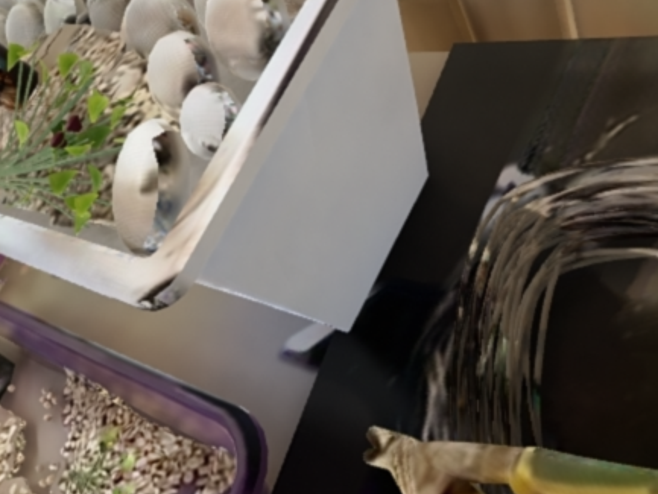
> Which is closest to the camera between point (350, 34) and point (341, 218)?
point (350, 34)
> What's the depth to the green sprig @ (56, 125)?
198 millimetres
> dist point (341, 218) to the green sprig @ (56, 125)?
96 millimetres
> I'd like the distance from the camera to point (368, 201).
228 millimetres
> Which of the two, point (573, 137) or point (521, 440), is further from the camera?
point (573, 137)
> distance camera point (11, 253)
181 millimetres
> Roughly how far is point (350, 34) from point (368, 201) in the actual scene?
62 millimetres
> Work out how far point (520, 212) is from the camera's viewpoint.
217 millimetres
